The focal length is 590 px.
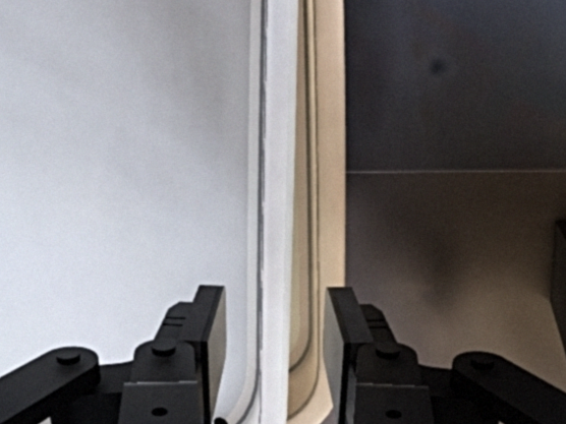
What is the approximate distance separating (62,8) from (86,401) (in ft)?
0.532

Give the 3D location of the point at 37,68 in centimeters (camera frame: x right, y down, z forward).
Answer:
(-9.9, -5.7, 21.8)

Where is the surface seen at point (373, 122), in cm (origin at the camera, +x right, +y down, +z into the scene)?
(3.2, -3.1, 20.3)

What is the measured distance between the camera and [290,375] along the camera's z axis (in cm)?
23.9

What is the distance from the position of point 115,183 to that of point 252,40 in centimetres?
7.6

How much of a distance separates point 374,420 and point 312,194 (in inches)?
5.32

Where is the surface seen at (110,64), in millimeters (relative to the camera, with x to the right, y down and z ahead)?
(-64, -54, 207)

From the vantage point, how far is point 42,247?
23.7 cm

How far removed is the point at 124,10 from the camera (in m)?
0.201

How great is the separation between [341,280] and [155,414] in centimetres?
11.8

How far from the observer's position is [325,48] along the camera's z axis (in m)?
0.174

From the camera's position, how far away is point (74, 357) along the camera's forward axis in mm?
106

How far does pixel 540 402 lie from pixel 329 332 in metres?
0.063

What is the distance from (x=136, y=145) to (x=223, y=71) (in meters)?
0.044

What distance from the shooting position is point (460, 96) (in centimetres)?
19.1

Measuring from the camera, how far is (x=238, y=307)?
214 mm

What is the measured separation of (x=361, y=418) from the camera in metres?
0.083

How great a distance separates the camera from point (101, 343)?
0.783ft
